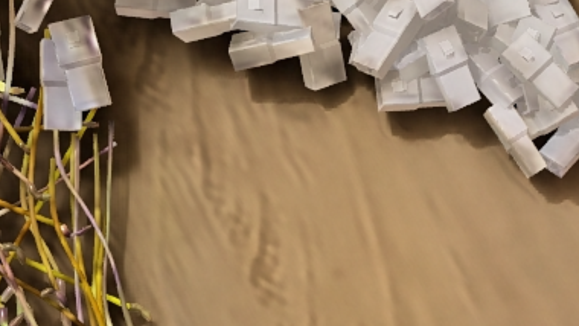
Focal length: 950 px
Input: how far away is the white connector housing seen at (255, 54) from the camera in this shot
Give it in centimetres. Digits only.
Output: 31.7
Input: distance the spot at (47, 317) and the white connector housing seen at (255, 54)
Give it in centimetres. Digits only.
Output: 11.0
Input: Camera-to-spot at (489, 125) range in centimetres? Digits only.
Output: 33.9
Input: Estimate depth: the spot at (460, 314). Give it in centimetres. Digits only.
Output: 32.5
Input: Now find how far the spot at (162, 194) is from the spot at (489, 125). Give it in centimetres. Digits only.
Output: 11.9
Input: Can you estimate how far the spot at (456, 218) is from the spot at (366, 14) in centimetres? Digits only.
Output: 7.8
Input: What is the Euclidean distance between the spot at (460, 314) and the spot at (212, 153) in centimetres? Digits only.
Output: 10.3
